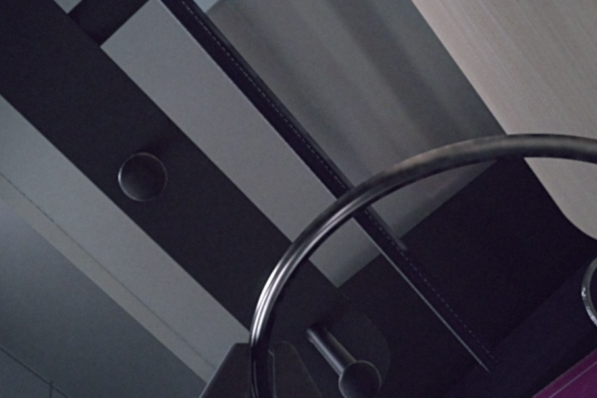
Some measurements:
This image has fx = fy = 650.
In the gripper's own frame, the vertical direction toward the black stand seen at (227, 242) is down.
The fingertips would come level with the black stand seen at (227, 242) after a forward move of 5.8 centimetres.
